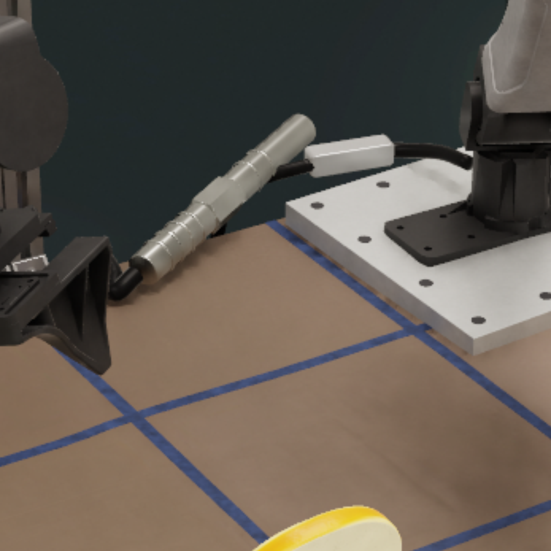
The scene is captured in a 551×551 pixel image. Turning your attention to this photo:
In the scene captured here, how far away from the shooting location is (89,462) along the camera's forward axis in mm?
1722

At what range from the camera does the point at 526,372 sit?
5.999ft

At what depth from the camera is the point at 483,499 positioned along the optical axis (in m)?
1.682

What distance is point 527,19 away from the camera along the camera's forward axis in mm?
1770

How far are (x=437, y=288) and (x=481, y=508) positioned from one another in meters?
0.275

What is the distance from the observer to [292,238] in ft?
6.596

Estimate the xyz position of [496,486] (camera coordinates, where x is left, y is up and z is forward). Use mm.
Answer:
(-149, -143, 1695)

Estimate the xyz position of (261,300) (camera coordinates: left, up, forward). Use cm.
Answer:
(1.1, -1.9, 192.2)

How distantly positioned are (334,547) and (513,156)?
2.521 ft

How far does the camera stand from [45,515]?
166.6 centimetres

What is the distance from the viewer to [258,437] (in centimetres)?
175.0

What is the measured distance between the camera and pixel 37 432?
1.756m

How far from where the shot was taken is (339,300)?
192.2cm

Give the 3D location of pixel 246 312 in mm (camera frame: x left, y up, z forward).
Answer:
(22, -28, 1907)
